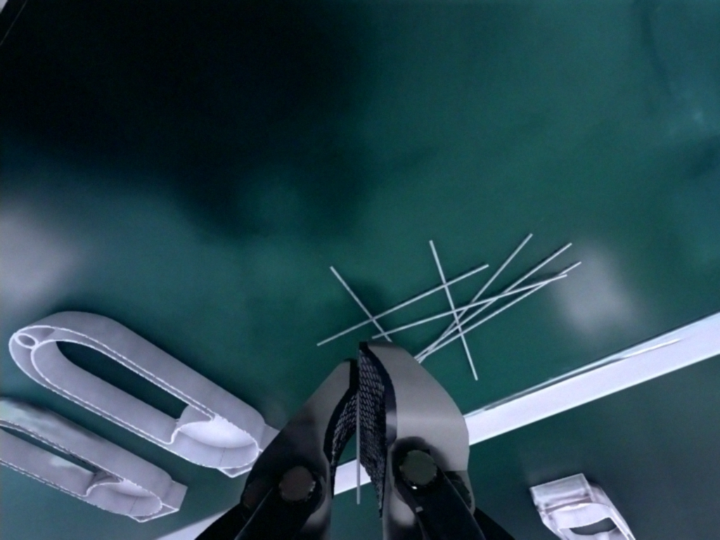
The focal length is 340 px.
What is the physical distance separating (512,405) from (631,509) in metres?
0.27

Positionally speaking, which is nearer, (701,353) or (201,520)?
(701,353)

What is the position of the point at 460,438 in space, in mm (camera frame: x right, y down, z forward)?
(24, 40, 82)

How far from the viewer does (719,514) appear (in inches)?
14.32

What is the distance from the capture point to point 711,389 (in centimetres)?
24.5

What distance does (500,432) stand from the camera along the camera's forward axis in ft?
0.84

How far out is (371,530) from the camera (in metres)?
0.39

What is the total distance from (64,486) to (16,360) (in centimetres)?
15.5

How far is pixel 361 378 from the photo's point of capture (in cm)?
10.1

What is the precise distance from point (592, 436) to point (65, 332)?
37.4 cm

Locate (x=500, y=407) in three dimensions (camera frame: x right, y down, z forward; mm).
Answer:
(98, 95, 238)

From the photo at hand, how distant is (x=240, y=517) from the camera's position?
8.1 cm

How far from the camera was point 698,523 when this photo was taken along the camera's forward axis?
14.85 inches

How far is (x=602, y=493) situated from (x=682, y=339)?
0.671ft

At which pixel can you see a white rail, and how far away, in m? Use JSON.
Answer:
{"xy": [488, 419], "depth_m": 0.246}

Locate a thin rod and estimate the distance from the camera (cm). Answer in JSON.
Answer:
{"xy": [365, 322], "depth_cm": 19.2}

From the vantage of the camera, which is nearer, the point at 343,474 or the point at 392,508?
the point at 392,508

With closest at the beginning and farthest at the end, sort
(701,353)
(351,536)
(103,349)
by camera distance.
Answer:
(103,349) < (701,353) < (351,536)

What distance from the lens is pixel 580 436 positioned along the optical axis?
10.97 inches
